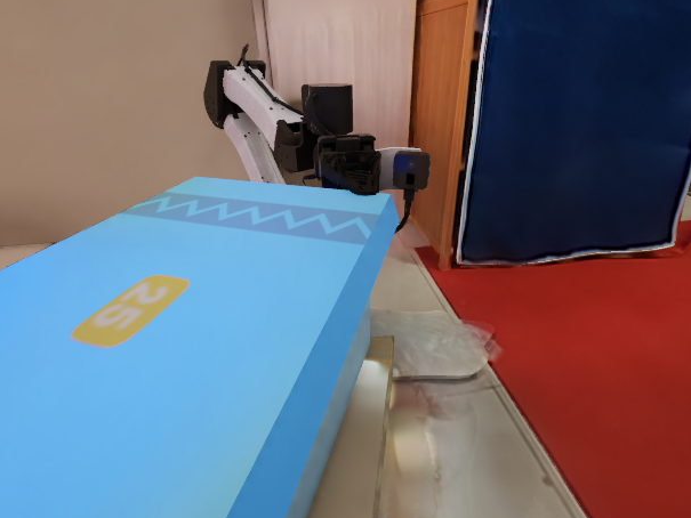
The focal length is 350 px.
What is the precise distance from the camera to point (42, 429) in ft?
0.46

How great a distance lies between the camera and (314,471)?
304 mm

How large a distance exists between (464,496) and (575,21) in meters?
0.70

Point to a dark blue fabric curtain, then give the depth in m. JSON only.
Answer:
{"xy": [607, 140], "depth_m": 0.625}

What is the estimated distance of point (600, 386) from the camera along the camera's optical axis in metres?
0.50

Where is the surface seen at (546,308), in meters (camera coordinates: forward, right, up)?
(0.639, 0.379, -0.088)

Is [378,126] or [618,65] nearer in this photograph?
[618,65]

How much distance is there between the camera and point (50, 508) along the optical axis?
4.63 inches

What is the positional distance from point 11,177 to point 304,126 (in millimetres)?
780

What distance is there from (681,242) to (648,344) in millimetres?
476

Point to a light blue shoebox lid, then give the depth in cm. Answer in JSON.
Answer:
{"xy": [159, 316], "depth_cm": 19.0}

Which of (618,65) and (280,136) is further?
(618,65)

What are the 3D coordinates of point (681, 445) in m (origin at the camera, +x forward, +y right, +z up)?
(0.422, 0.413, -0.225)

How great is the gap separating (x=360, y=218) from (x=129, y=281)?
0.530 feet

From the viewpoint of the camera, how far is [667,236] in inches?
28.87

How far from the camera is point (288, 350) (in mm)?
165

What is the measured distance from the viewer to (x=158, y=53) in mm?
719

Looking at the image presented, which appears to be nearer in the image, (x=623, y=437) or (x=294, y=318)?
(x=294, y=318)

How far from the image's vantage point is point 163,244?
0.26 m
